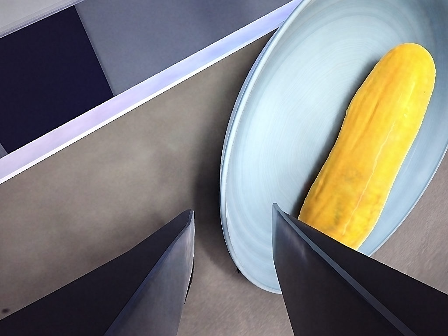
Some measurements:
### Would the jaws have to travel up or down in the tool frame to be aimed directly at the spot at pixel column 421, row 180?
down

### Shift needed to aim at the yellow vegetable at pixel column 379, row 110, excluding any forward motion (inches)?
right 3.1, up 0.9

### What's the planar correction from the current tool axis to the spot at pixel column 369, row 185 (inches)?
right 2.9, down 0.5

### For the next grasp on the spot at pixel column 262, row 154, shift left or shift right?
right

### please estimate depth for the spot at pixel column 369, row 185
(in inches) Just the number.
6.0

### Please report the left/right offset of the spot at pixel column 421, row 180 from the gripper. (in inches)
right 6.0

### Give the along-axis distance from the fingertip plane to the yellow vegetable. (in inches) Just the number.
2.3

